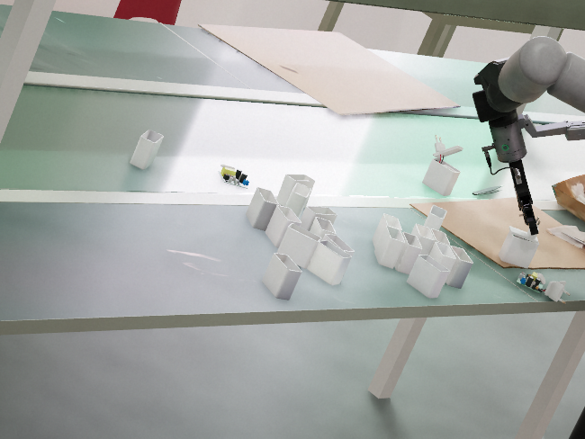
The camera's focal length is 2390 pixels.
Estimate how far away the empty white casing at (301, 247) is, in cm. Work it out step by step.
Actual span: about 5.8 cm
Edge pixels: (283, 238), (313, 253)
Apparent span = sqrt((313 - 283)^2 + (253 - 238)^2) = 34 px
Depth = focal length * actual span / apparent span = 2390 * 5.8 / 34 = 407.7 cm
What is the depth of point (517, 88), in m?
4.22
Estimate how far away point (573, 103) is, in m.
4.17
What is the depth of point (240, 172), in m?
4.42
